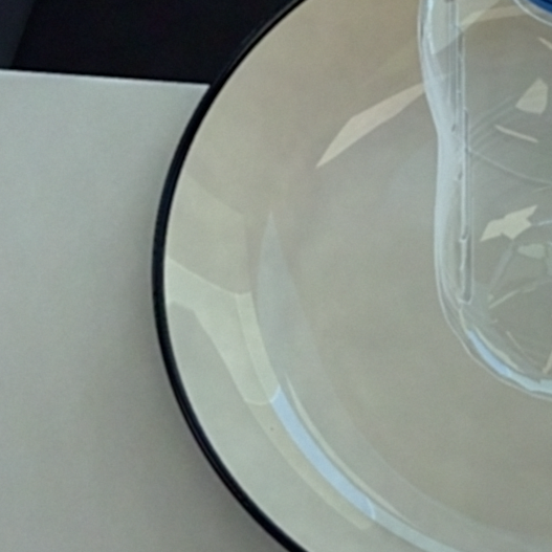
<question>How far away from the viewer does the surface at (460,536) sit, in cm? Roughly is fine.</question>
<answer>60 centimetres.</answer>
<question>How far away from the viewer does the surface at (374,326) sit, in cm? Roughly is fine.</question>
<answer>62 centimetres.</answer>
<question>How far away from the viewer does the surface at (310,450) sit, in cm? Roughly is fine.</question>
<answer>61 centimetres.</answer>
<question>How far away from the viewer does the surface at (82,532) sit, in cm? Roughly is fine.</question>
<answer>62 centimetres.</answer>
